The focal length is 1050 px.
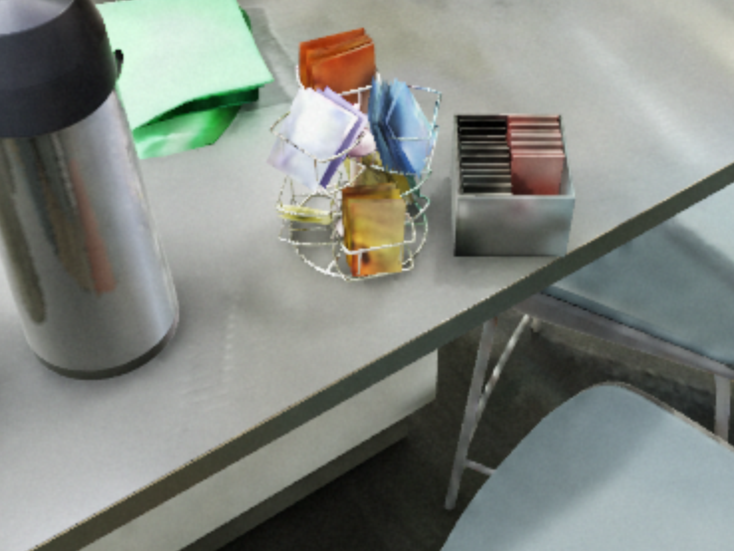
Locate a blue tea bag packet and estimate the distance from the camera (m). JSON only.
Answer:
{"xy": [402, 126], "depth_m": 0.972}

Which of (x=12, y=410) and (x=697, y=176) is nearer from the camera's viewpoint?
(x=12, y=410)

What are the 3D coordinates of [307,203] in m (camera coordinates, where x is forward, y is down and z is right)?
(1.150, -0.079, -0.065)

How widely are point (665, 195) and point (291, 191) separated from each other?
41.0cm

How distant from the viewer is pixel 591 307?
1.47 metres

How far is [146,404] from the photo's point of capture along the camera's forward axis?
973 mm

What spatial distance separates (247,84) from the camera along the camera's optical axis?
122.0cm

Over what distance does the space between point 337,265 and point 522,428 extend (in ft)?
3.74

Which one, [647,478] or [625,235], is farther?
[647,478]

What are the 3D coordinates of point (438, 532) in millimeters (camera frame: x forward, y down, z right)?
(1962, 473, 132)

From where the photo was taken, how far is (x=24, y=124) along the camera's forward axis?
772mm

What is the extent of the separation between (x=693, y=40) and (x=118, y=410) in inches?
33.80

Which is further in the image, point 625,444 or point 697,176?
point 625,444

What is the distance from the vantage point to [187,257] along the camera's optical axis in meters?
1.10

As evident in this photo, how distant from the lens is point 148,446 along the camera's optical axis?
942 mm

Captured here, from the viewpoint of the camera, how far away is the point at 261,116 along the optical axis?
1.25 meters

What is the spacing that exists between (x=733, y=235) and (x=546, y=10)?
19.37 inches

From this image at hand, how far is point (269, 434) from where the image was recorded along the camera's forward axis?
97.7cm

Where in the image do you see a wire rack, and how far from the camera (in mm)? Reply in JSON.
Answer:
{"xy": [357, 156], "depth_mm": 1015}
